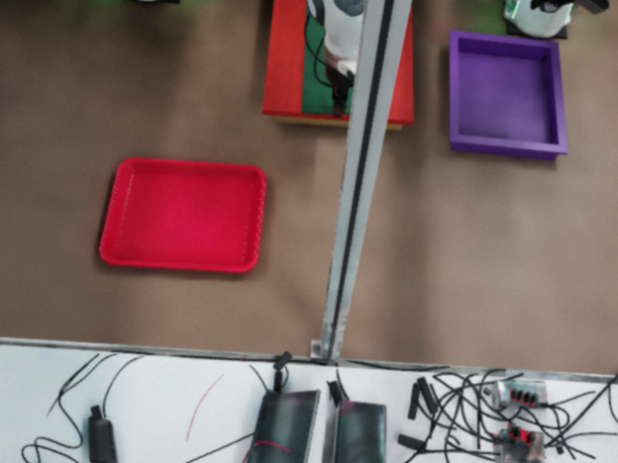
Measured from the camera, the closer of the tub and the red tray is the red tray.
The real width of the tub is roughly 0.3 metres.
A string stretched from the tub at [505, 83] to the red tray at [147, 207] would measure 1.0 metres.
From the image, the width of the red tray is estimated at 0.3 metres.
